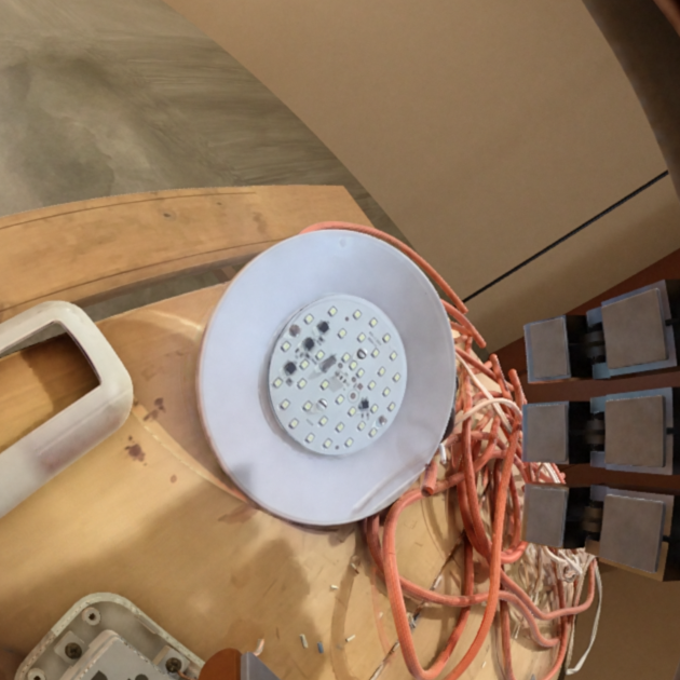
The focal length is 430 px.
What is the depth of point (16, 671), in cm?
11.3
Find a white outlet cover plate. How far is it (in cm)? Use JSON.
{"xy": [37, 451], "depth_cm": 13.9}
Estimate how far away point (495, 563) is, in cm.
25.0
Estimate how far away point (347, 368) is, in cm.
21.9
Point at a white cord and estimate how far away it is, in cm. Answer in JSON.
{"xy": [568, 571], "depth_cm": 32.9}
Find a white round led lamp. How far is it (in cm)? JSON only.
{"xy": [326, 422], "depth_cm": 21.8}
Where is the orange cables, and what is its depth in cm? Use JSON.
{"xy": [466, 331], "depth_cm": 38.8}
